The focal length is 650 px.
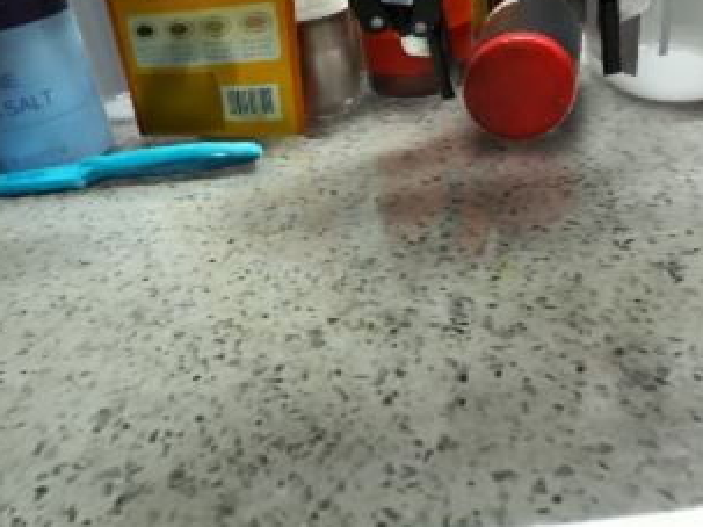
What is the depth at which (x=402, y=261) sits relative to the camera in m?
0.231

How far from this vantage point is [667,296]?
19.4cm

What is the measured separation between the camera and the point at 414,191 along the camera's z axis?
27.7 cm

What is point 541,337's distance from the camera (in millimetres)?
186

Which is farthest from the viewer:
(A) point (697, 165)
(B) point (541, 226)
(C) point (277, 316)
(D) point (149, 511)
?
(A) point (697, 165)

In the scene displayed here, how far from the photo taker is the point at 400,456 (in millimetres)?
158

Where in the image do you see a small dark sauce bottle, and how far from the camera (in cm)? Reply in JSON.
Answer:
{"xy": [541, 82], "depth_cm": 28.3}

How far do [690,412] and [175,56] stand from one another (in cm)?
30.5

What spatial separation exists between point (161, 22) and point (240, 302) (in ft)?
0.665

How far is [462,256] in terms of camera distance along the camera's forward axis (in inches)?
8.98

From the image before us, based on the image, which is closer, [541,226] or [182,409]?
[182,409]

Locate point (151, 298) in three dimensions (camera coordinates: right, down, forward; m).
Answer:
(-0.073, 0.013, 0.235)

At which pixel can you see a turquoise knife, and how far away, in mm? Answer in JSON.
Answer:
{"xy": [198, 156], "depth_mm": 322}

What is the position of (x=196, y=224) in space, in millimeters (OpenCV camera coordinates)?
(-69, -18, 283)

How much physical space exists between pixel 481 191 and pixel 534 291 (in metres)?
0.073

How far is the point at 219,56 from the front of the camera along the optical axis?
0.346 meters

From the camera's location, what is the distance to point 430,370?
18.2 centimetres

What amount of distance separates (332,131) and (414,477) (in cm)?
23.9

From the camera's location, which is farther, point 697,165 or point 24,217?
point 24,217
